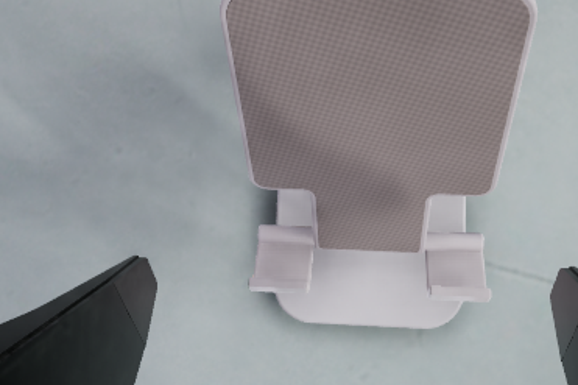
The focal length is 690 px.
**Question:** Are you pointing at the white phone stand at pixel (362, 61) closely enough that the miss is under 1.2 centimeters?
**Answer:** no

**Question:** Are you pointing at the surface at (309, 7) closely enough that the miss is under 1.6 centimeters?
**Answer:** no

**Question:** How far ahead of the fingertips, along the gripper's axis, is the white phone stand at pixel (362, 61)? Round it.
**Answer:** About 3 centimeters along the axis.

